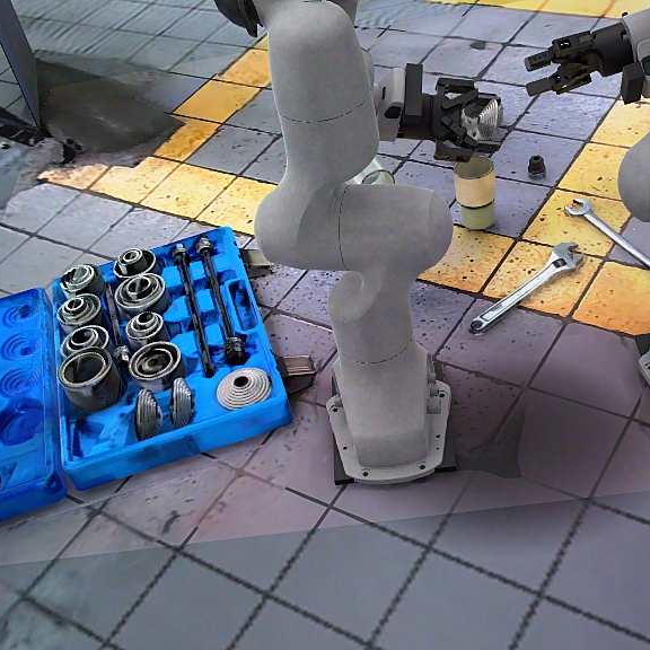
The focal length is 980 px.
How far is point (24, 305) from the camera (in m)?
1.787
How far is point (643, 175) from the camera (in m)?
1.152
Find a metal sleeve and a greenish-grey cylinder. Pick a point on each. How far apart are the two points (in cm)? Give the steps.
Metal sleeve: at (465, 175), depth ≈ 171.0 cm
Greenish-grey cylinder: at (479, 214), depth ≈ 169.6 cm
Offset across the image ≈ 7.4 cm
Depth offset = 171.0 - 169.6 = 1.4 cm
Straight-line distance = √(offset across the image² + depth offset²) = √(7.4² + 1.4²) = 7.5 cm
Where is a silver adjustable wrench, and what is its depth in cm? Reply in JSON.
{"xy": [552, 270], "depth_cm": 160.1}
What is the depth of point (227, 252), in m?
1.753
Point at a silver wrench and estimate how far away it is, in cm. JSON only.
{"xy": [639, 256], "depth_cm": 158.9}
